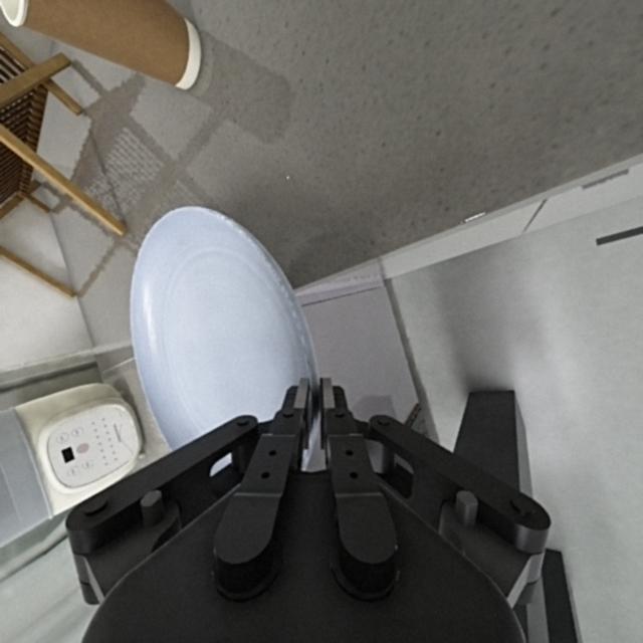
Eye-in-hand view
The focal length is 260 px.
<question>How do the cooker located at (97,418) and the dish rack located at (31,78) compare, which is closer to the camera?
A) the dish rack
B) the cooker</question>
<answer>A) the dish rack</answer>
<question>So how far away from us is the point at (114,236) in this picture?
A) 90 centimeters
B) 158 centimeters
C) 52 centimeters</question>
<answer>C) 52 centimeters</answer>
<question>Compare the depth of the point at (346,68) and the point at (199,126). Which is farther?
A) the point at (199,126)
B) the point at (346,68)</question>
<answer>A) the point at (199,126)</answer>
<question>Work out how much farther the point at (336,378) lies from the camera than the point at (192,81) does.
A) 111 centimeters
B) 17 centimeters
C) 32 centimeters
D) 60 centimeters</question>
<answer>C) 32 centimeters</answer>
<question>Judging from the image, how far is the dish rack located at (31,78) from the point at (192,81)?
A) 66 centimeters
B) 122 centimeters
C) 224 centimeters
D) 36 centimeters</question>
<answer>D) 36 centimeters</answer>
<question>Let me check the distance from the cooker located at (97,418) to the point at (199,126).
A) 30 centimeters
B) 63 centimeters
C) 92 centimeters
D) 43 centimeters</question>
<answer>B) 63 centimeters</answer>
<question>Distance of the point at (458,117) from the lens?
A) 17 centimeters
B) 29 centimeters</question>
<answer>A) 17 centimeters</answer>
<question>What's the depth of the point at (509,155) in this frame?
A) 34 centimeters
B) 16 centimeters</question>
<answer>B) 16 centimeters</answer>
